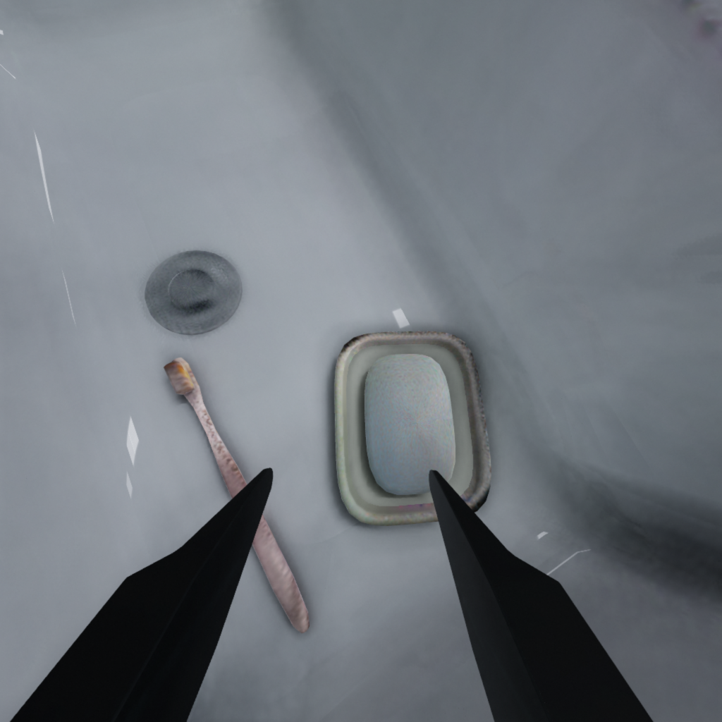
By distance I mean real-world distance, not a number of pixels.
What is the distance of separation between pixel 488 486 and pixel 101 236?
1.104 feet

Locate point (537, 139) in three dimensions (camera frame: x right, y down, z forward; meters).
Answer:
(0.093, -0.116, 0.118)

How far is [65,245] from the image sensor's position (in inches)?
6.26

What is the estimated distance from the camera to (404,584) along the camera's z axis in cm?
14.4

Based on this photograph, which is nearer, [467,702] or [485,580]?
[485,580]

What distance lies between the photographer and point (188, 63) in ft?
0.691

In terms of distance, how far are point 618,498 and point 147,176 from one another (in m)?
0.423

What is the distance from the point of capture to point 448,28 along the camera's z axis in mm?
132

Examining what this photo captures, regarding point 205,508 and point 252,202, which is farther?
point 252,202

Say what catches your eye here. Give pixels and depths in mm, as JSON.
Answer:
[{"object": "toothbrush", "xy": [278, 565], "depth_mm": 137}]

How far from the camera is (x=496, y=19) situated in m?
0.114

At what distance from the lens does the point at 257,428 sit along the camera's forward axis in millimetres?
159

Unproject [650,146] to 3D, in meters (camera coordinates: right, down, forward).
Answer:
(0.116, -0.086, 0.090)

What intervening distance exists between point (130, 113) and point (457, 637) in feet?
1.517

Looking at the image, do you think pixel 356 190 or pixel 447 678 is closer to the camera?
pixel 447 678

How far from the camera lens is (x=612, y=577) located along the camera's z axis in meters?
0.128

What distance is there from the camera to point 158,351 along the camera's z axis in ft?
0.526

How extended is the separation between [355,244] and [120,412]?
0.672ft
